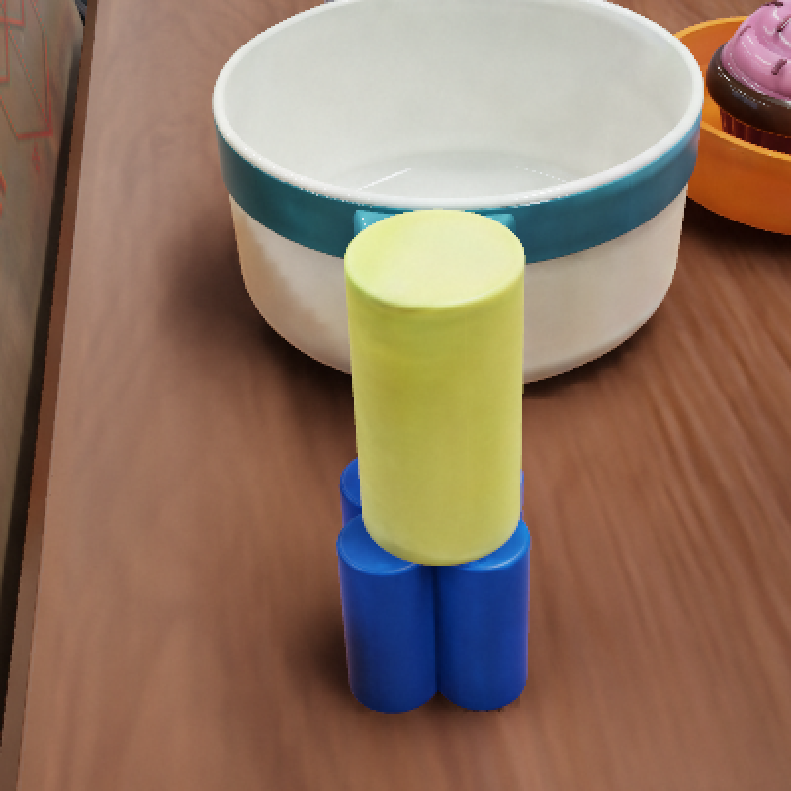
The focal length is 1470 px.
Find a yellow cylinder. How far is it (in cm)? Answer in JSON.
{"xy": [432, 394], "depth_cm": 24.3}
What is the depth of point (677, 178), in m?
0.354
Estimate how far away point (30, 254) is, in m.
0.510
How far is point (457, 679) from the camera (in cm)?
28.7
